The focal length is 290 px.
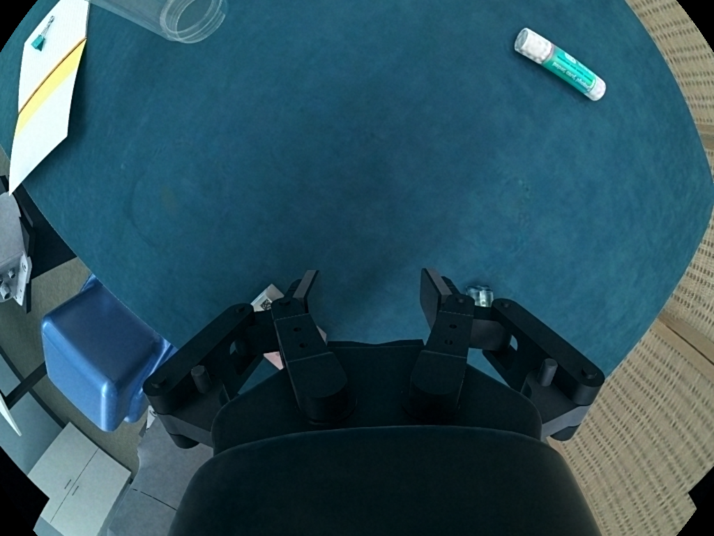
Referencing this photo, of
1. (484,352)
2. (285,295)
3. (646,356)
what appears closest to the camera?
(484,352)

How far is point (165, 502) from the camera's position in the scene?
7.65 inches

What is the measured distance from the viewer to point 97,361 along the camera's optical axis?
0.314 metres

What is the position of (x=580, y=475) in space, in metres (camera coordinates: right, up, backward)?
(0.560, -0.519, -0.427)

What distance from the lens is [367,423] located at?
0.058m

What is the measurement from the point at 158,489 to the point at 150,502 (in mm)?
22

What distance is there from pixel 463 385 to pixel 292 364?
0.044 meters

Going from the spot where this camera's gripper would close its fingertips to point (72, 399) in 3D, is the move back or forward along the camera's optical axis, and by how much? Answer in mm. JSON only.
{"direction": "forward", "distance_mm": 166}

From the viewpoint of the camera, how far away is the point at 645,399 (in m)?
0.350

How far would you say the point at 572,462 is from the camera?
47.3 centimetres

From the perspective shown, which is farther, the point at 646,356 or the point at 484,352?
the point at 646,356

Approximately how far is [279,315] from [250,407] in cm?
4.5

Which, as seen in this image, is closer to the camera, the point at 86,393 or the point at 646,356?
the point at 86,393

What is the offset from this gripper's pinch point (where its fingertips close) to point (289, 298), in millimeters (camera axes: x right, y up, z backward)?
(-36, -2, 41)

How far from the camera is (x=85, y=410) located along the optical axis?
1.067 feet

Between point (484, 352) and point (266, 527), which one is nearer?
point (266, 527)

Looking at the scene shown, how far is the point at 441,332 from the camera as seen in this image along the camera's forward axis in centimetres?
8.1

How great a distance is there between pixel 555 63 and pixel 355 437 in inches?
11.33

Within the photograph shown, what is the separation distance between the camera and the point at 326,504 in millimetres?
19

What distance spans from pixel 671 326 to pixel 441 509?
749 mm

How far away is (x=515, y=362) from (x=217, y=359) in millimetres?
104

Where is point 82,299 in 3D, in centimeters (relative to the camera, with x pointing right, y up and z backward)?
(-51.4, -5.8, -36.1)

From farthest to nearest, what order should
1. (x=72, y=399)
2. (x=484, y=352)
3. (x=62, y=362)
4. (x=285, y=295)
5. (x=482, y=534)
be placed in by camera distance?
(x=72, y=399) → (x=62, y=362) → (x=285, y=295) → (x=484, y=352) → (x=482, y=534)

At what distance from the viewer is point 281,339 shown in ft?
0.263

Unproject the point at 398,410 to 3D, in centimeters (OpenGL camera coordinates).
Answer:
(1.0, -3.3, -6.1)

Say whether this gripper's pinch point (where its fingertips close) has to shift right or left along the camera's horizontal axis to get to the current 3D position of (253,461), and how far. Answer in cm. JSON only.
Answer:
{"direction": "left", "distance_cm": 2.0}

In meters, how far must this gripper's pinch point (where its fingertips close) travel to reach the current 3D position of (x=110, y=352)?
0.484
